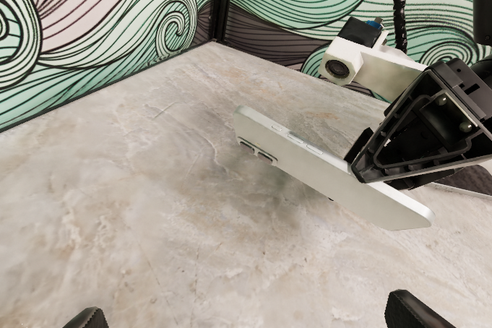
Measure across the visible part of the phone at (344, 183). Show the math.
Actual size ≈ 14.6 cm
Endpoints: (233, 121), (422, 227)
Size in pixels = √((422 - 233)² + (227 - 121)²) = 217 px
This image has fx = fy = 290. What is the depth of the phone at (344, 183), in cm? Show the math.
Depth = focal length × actual size / size in pixels = 290 × 14.6 / 217 = 19.5 cm
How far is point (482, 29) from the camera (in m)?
0.22
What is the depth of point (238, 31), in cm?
70.1
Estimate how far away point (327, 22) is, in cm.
61.3
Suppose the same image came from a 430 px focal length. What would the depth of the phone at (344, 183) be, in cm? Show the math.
Depth = focal length × actual size / size in pixels = 430 × 14.6 / 217 = 28.9 cm
